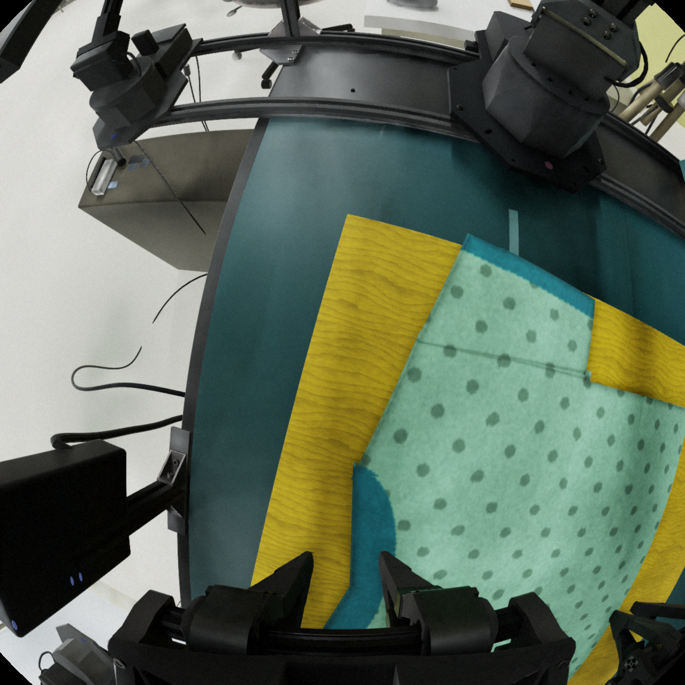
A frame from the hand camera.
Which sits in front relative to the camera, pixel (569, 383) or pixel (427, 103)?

pixel (569, 383)

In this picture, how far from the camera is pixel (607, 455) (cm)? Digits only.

16.5

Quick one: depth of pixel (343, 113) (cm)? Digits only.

29.0

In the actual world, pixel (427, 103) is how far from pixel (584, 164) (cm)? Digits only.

20.2

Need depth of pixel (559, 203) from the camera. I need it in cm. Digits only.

28.9

